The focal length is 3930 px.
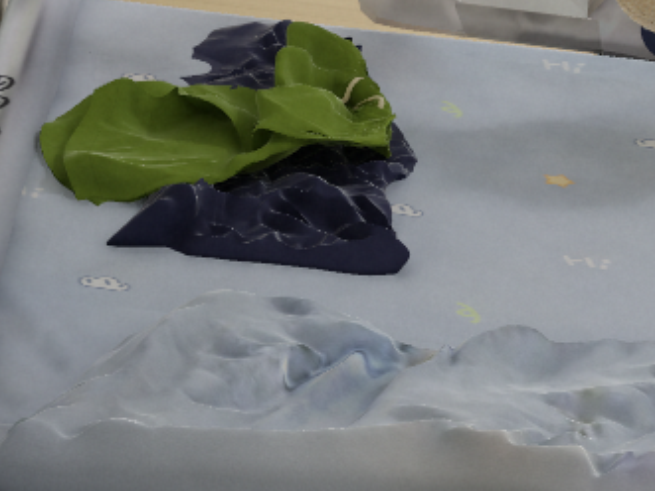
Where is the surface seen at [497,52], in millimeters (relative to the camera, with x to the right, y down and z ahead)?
(210, -238, 4844)

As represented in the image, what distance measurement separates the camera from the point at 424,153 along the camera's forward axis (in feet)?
14.731

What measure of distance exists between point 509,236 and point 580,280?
0.127 meters

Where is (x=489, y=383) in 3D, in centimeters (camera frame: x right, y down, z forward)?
(15.9, 13.5, 385.8)

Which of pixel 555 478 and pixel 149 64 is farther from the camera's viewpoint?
pixel 149 64

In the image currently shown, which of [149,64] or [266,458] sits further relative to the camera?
[149,64]

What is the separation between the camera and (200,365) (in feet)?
12.385

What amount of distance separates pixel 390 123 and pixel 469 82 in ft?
1.137

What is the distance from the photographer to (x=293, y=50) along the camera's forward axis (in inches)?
175.56

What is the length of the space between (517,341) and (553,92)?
2.801 feet

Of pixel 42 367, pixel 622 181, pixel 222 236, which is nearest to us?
pixel 42 367

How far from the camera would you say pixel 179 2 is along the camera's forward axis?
20.614 ft

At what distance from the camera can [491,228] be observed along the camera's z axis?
4295mm

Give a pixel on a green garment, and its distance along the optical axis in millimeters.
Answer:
[145,119], 4435 millimeters

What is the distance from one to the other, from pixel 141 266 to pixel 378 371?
13.35 inches

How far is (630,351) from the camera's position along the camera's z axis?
3996 millimetres

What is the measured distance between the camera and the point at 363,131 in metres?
4.364

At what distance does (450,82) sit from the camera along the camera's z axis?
186.20 inches
